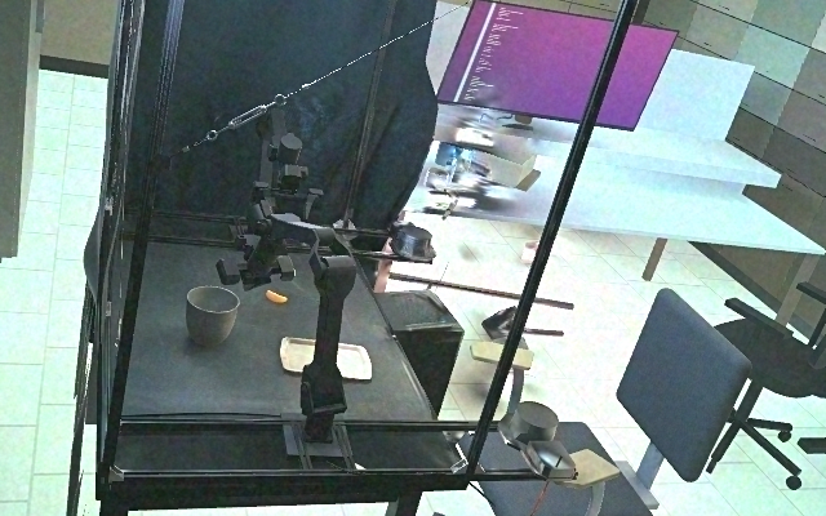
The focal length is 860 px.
breadth of the grey round container at <213, 307> (meters):
0.12
